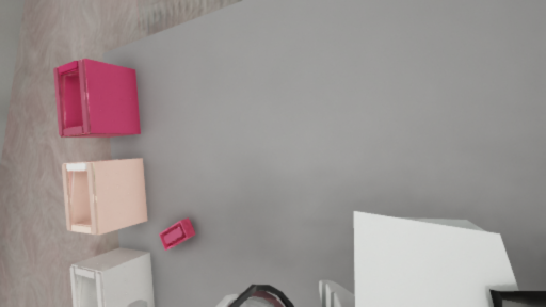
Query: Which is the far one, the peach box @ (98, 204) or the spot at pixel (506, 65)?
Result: That would be the peach box @ (98, 204).
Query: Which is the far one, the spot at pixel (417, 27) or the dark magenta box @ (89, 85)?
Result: That would be the dark magenta box @ (89, 85).
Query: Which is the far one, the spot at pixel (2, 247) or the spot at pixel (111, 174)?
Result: That would be the spot at pixel (2, 247).
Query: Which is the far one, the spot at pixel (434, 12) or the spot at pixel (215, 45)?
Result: That would be the spot at pixel (215, 45).
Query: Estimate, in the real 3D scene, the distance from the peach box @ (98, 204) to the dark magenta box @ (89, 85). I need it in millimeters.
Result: Roughly 99 mm.
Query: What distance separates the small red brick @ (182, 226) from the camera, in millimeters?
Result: It's about 247 mm away.
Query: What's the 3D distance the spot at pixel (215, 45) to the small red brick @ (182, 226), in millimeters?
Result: ~152 mm
